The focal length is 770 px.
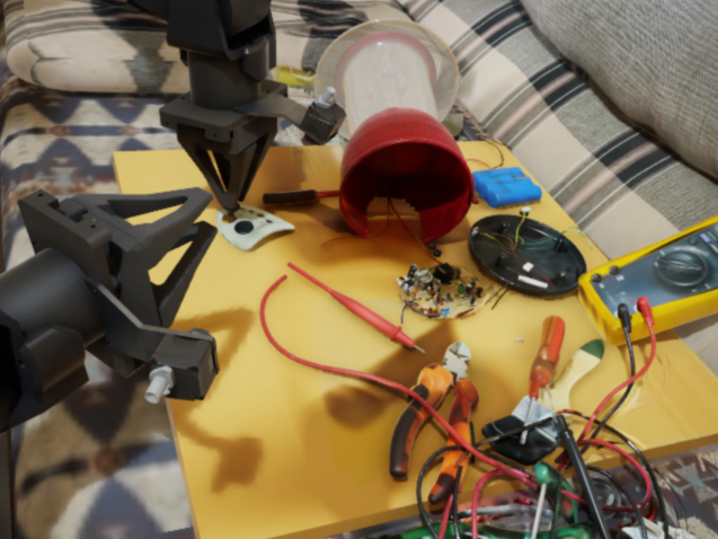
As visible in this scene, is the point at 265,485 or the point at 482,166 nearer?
the point at 265,485

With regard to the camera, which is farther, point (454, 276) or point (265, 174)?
point (265, 174)

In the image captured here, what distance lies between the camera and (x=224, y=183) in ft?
2.286

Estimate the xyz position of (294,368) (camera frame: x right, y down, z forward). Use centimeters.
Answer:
(-4.9, 7.6, 59.3)

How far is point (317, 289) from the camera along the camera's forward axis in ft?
2.194

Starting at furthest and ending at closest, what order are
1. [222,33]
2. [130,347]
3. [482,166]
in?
[482,166], [222,33], [130,347]

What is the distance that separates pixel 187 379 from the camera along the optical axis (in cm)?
37.5

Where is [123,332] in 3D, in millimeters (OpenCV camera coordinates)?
(-124, 33, 407)

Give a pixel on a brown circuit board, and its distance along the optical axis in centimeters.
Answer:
(440, 297), 68.9 centimeters

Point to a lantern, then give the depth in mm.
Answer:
(384, 64), 798 mm

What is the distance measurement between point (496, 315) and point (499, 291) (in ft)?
0.115

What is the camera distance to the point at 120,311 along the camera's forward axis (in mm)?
396

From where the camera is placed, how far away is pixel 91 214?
428mm

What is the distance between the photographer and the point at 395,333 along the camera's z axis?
2.063 ft

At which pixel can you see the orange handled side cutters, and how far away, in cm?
[442,378], 59.7 cm

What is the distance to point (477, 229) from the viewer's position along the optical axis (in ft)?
2.498

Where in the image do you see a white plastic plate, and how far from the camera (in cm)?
(276, 226), 70.7 cm

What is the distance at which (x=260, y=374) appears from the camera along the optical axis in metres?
0.581

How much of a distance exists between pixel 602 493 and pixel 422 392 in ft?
0.504

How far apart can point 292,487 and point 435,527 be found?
9.9 centimetres

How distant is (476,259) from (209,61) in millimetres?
306
